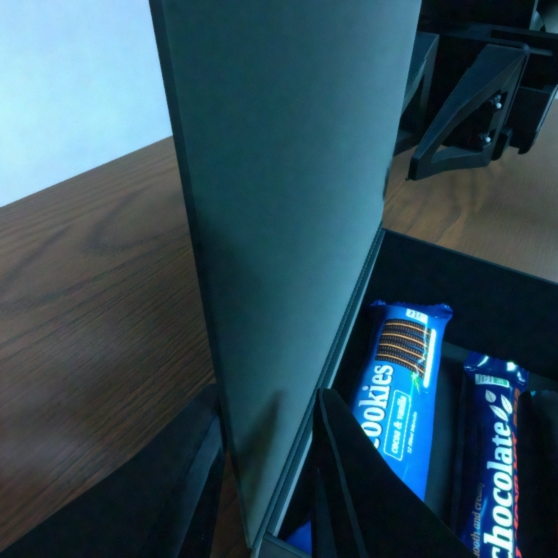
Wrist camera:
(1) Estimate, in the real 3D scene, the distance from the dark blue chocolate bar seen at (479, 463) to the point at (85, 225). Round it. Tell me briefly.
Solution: Roughly 34 cm in a straight line.
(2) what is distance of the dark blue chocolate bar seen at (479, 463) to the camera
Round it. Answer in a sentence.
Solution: It's roughly 22 cm from the lens.
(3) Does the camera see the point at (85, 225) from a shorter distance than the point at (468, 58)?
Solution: no
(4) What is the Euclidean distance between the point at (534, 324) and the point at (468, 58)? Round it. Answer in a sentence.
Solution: It's about 17 cm.
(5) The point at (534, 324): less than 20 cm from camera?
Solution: no
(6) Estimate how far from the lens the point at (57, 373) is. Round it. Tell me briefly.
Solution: Around 26 cm.
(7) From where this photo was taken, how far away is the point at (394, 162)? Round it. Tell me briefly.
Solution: Close to 51 cm.
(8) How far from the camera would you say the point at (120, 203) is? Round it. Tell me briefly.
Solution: Maybe 39 cm.
